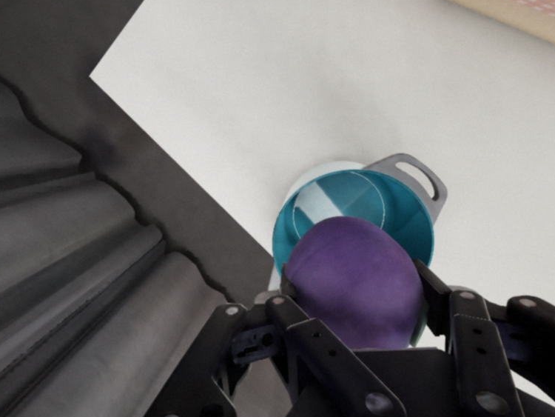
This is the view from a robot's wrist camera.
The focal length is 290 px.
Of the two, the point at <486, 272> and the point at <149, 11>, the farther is the point at <486, 272>.
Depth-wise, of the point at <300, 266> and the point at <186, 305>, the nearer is the point at <300, 266>.
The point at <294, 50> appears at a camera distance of 25.3 cm.
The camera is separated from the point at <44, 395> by 51.6 cm.
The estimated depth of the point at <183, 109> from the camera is 27.3 cm.
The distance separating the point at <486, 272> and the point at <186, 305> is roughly 86.8 cm.
